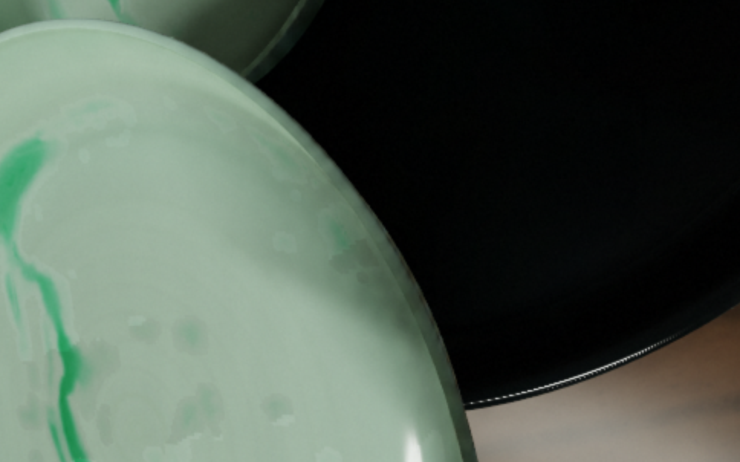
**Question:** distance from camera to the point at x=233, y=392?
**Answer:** 10 centimetres

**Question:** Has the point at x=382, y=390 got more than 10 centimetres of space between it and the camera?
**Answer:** nope

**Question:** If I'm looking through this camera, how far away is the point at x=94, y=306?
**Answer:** 12 centimetres

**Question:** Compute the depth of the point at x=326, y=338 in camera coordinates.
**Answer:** 9 centimetres

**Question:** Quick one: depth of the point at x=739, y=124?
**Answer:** 11 centimetres

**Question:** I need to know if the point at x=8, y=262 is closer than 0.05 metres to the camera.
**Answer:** nope

